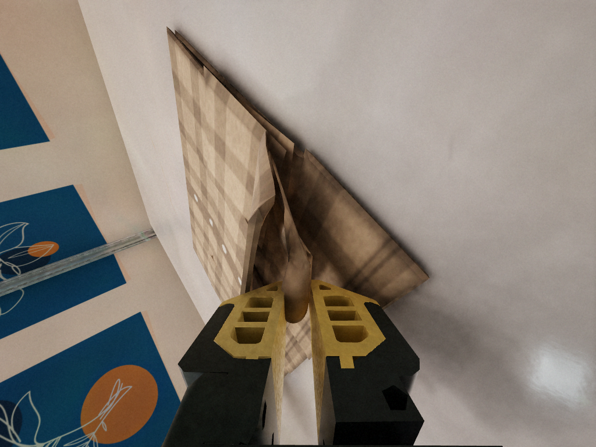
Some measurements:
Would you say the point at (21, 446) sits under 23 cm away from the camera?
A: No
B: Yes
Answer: A: No
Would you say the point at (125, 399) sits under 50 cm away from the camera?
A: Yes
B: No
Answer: B: No
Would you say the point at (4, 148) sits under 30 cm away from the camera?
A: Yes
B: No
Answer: B: No
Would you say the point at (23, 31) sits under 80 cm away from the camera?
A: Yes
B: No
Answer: A: Yes
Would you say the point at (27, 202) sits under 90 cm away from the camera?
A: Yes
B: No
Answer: A: Yes
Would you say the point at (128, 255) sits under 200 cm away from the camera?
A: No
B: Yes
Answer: B: Yes
